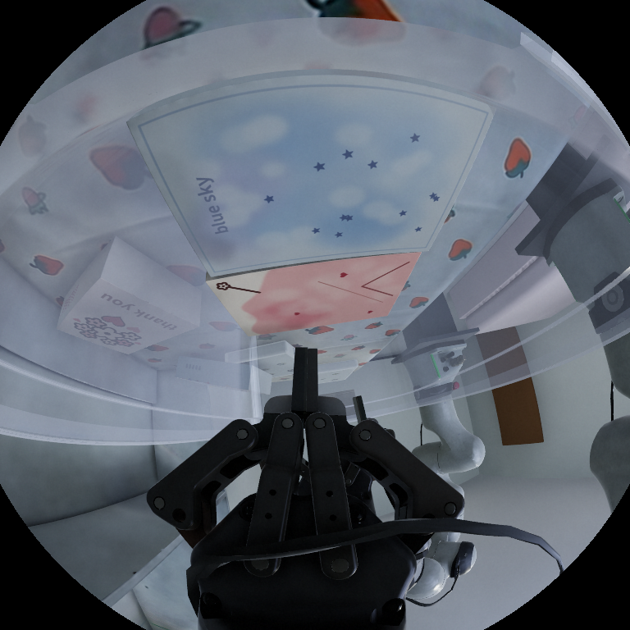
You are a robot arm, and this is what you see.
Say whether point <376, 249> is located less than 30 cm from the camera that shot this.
Yes.
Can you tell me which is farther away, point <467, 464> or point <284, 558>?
Point <467, 464>.
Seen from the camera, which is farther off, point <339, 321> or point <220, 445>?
Point <339, 321>.
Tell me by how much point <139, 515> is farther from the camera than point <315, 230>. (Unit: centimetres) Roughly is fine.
Roughly 8 cm.
